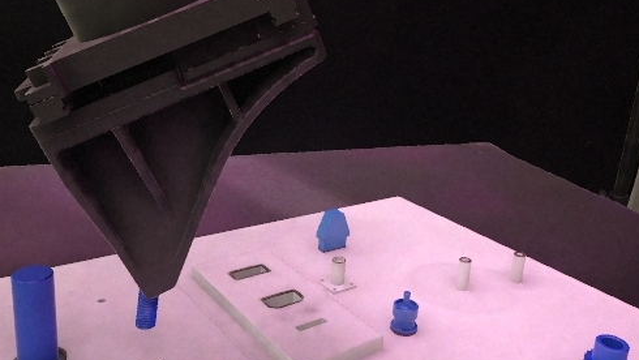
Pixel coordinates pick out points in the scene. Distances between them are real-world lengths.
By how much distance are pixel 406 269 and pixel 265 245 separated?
0.096 metres

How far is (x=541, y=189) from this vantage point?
1.927ft

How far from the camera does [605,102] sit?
1.032 meters

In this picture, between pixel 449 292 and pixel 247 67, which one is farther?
pixel 449 292

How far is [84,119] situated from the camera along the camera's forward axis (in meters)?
0.204

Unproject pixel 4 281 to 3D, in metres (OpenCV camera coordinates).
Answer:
(-0.175, 0.056, 0.359)

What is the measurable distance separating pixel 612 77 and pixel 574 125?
101 mm

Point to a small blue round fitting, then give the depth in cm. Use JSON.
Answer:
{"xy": [408, 312], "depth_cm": 32.1}

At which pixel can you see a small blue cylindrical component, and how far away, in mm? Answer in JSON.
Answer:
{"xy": [601, 359], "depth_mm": 288}

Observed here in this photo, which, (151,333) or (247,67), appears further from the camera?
(151,333)

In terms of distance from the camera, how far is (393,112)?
1072mm

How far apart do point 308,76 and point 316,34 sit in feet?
2.830

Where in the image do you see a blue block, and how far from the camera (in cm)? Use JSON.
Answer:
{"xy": [331, 232], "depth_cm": 41.2}

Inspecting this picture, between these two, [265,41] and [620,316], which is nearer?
[265,41]

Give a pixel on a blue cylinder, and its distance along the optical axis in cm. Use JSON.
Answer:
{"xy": [33, 354], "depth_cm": 26.9}

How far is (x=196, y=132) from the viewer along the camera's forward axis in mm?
233

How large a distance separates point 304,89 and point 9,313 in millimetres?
805

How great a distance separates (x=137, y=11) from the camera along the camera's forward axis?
0.657 feet

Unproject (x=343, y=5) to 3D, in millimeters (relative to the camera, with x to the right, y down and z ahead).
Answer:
(41, -291, 1020)

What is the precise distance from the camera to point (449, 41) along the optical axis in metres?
1.023

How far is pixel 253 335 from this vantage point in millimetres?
316
